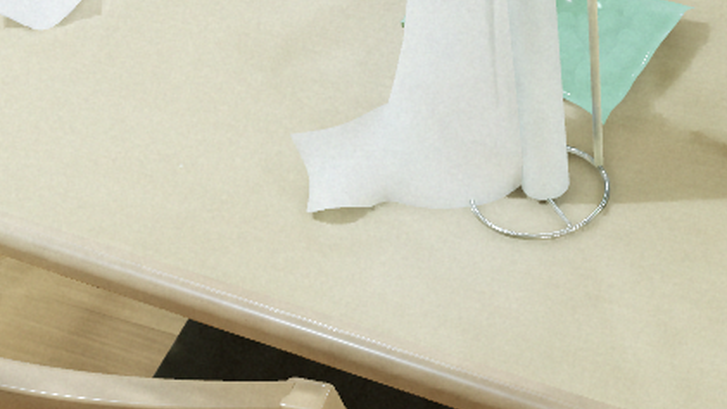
(1) How far from the camera would you say the paper towel holder located at (596, 213) is? Tell me briefly.
Solution: Estimated at 1.08 m.
(2) Is the spot at pixel (12, 118) at a shallower depth than the spot at pixel (624, 209)?
Solution: No
(3) What is the Euclidean distance between the spot at pixel (145, 147) and the paper towel holder located at (596, 213)? Tell me briefly.
Solution: roughly 0.45 m
(4) Is the spot at pixel (491, 19) further away from the camera than the spot at pixel (354, 9)?
Solution: No
